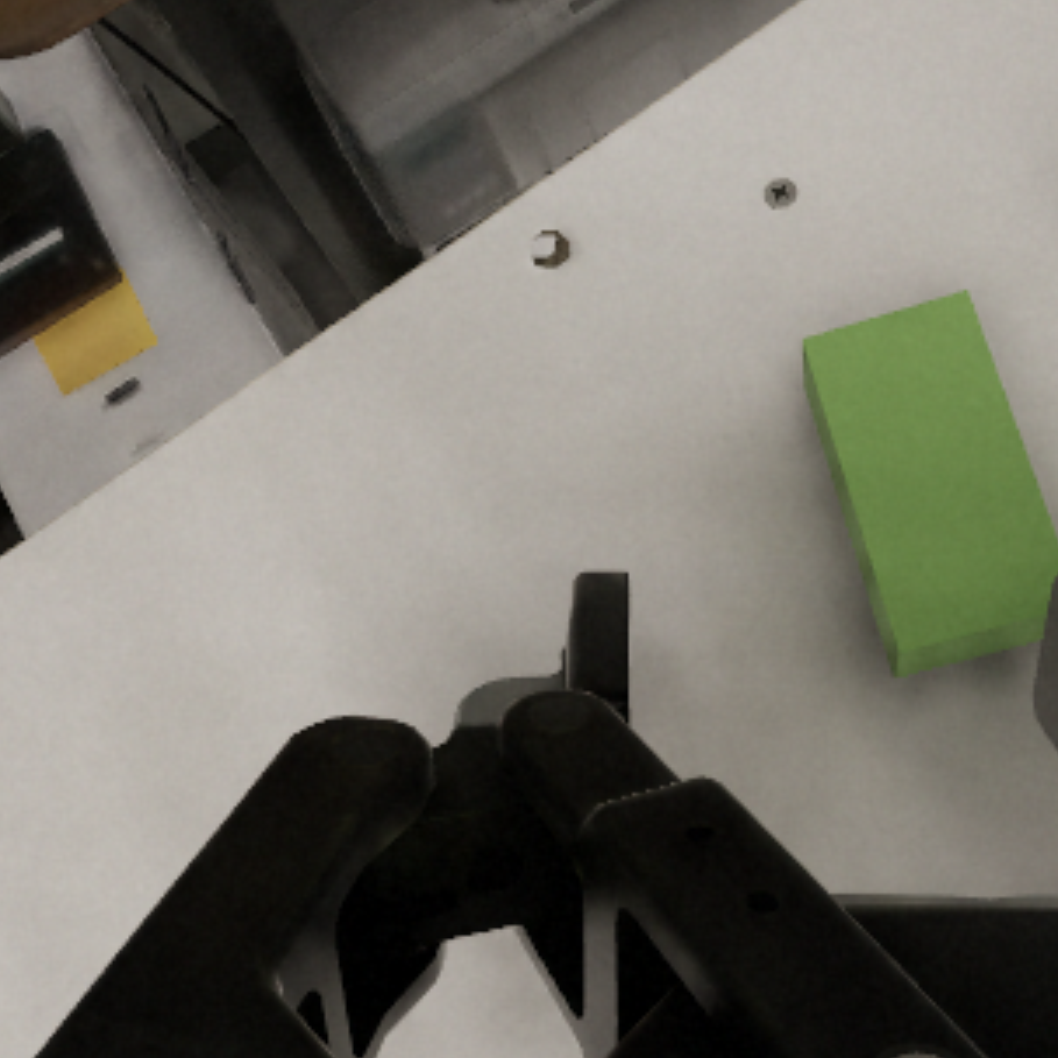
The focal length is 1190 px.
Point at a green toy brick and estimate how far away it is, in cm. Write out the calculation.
Pixel: (934, 574)
Endpoints: (886, 314), (989, 652)
Apparent size = sqrt((989 - 886)**2 + (652 - 314)**2) = 353 px
Physical size ~ 6.6 cm
Depth = focal length * physical size / apparent size = 1190 * 6.6 / 353 = 22.2 cm
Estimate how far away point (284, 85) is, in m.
0.91
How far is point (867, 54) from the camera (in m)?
0.27
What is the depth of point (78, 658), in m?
0.26
